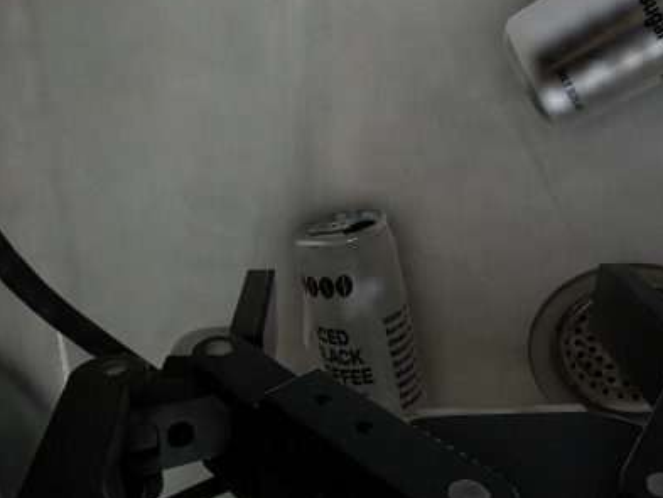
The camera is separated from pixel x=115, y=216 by 0.208 m.
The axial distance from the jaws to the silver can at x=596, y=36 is 0.083 m.
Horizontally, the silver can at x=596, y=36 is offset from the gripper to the right.
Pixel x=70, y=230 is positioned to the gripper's left.
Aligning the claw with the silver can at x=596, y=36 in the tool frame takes 0.080 m right and 0.067 m up.
